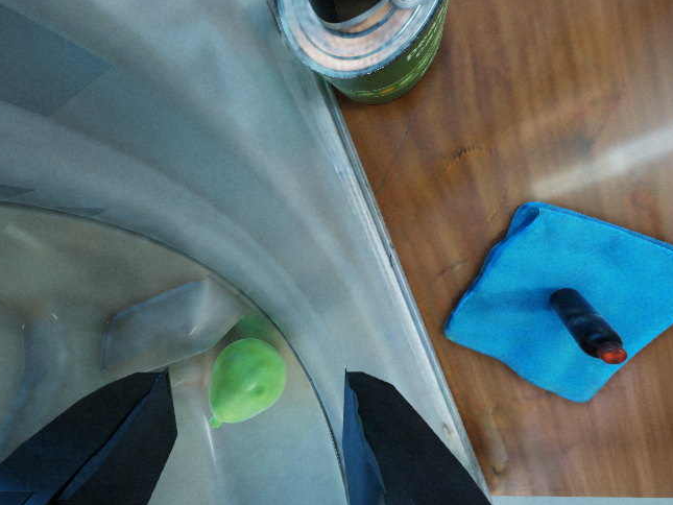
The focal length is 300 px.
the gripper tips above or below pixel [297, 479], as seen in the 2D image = above
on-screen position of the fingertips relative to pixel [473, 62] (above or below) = below
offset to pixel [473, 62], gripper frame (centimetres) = right: 10.7 / up: 12.8 / forward: 12.1
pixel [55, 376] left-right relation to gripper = left
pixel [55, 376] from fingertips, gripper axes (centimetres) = left: 9.1 / down: 1.5 / forward: 3.7
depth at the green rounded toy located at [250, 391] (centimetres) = 12.8
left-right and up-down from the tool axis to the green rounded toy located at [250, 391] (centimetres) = left: 0.9 / down: 2.1
